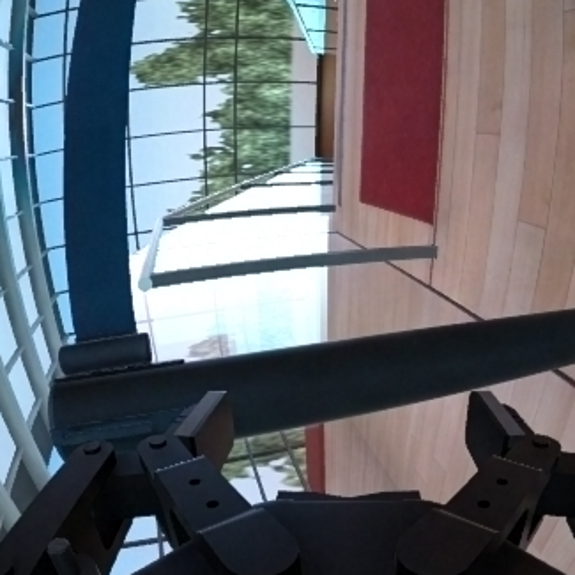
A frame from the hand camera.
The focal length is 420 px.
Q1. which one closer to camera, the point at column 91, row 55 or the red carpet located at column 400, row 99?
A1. The point at column 91, row 55.

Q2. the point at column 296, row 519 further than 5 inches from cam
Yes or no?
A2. No.

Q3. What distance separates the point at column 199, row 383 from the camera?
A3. 10.7 inches.

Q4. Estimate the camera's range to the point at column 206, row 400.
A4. 5.3 inches.

